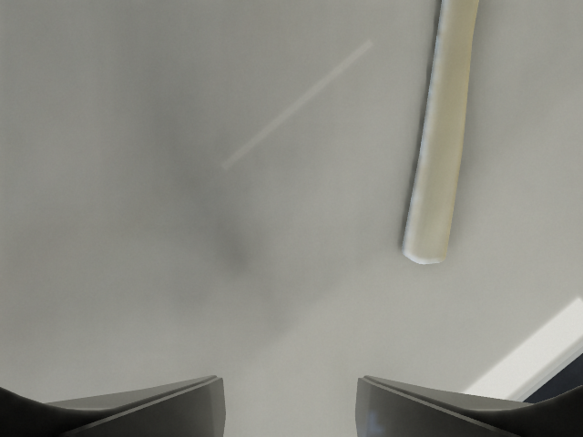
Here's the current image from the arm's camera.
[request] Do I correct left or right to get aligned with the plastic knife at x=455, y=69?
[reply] right
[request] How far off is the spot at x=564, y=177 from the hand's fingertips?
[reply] about 9.3 cm
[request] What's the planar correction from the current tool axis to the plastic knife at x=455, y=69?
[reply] right: 4.3 cm, up: 5.4 cm
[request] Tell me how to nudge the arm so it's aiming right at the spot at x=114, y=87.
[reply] left: 4.7 cm, up: 4.9 cm
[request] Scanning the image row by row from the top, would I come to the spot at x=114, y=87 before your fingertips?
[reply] yes
